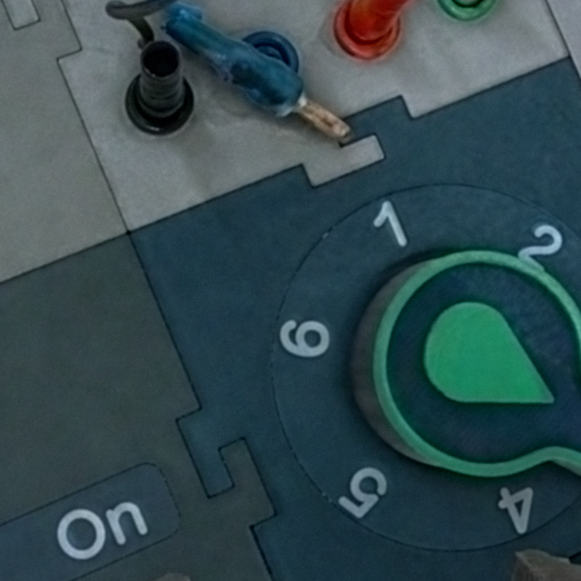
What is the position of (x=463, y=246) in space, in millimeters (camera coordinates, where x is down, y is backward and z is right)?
(-9, -234, 36)

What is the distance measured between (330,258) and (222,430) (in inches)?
1.59

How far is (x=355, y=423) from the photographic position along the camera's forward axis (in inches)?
8.97

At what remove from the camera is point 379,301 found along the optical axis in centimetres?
22.1

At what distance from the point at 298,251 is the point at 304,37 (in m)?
0.044

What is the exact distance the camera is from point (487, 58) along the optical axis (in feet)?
0.779

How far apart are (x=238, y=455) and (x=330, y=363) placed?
0.026 m

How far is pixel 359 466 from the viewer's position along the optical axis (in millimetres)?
227

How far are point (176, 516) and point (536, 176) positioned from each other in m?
0.101

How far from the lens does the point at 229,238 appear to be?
0.746ft

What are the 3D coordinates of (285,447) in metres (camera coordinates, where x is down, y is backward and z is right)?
(0.031, -0.226, -0.001)

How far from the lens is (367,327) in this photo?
0.221 metres

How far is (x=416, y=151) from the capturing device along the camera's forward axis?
0.234 m

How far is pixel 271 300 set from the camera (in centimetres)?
22.8

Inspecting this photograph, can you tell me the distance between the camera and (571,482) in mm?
233

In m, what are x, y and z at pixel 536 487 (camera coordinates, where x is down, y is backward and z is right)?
(0.040, -0.232, 0.050)

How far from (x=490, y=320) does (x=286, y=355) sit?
42 millimetres

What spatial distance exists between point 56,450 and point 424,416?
70 mm
